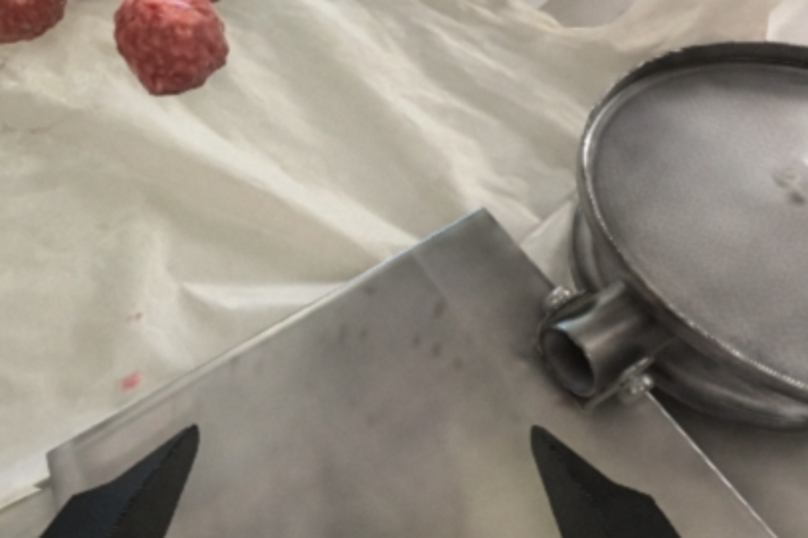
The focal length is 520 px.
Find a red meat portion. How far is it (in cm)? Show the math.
Position in the image: (159, 20)
Edge pixels: (126, 64), (213, 6)
Apparent size = √((213 - 126)² + (64 - 6)²) = 105 px
Real size ≈ 6.8 cm
Depth = focal length · real size / apparent size = 520 · 6.8 / 105 = 33.7 cm
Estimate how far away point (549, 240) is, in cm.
25.6
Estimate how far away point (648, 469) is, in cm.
17.1
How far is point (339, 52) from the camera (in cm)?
34.2
